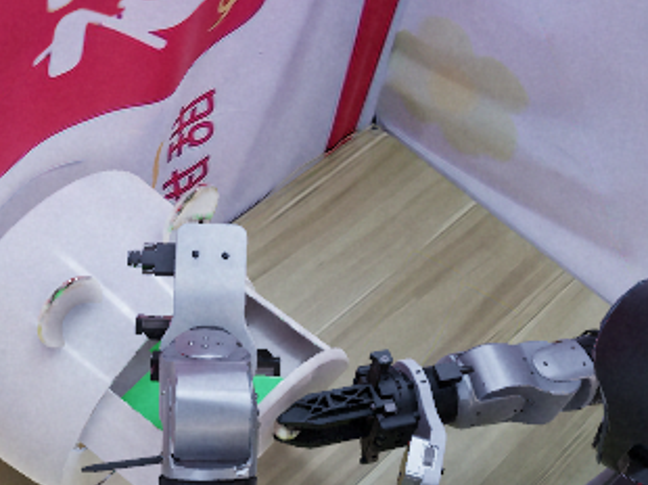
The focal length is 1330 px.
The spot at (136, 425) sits 3.2 ft from the camera.
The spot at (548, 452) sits 4.3 ft from the camera.
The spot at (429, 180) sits 5.0 ft from the camera.
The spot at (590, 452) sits 4.3 ft from the camera.
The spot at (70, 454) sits 3.3 ft from the camera.
